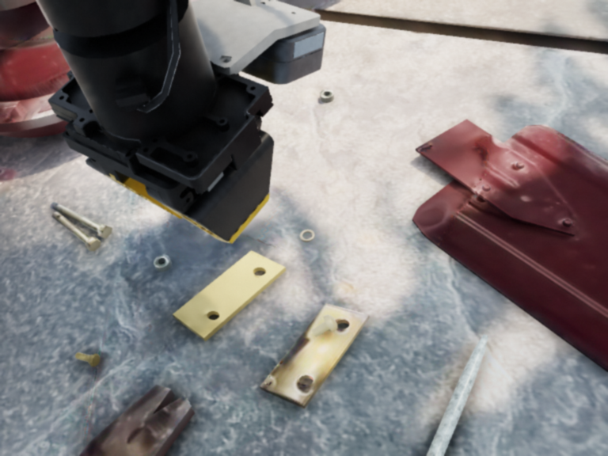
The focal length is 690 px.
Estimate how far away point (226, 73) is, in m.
0.316
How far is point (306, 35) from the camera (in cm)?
34.8
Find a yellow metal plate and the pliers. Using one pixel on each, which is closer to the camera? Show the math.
Yellow metal plate: pixel (194, 314), depth ≈ 41.4 cm
Pliers: pixel (153, 437), depth ≈ 36.3 cm
Comparison: 36.3 < 41.4
Closer: pliers
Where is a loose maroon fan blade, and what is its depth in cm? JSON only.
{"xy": [540, 241], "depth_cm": 41.7}
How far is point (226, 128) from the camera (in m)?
0.300
